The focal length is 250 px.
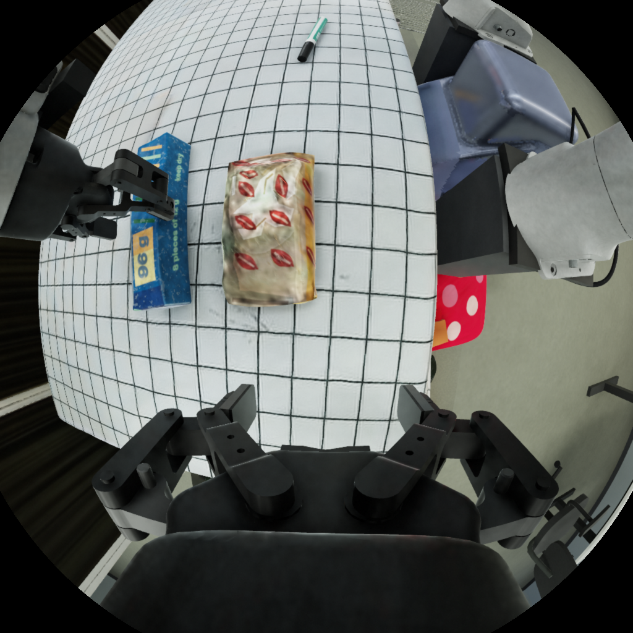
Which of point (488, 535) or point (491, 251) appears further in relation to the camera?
point (491, 251)

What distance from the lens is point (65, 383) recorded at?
0.289 metres

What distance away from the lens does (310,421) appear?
0.268m

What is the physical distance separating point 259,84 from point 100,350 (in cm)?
44.7

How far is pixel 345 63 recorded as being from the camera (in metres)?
0.218

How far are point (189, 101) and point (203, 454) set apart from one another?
423 millimetres

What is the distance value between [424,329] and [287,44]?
1.516 ft

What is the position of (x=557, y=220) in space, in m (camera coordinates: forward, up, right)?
(0.161, 0.101, 0.255)

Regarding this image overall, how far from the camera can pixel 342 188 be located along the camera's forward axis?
0.241 meters

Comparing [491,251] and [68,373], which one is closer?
[491,251]

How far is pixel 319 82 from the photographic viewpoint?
0.224 m

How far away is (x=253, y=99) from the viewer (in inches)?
9.07

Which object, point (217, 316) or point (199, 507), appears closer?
point (199, 507)

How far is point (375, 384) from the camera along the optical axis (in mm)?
260

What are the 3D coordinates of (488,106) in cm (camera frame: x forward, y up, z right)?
(24.3, 35.9, 29.5)

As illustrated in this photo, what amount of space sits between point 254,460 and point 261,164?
9.34 inches

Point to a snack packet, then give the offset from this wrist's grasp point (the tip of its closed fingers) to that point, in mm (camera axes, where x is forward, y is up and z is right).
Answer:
(271, 197), offset (57, 155, -46)

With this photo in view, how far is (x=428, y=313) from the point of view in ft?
0.820
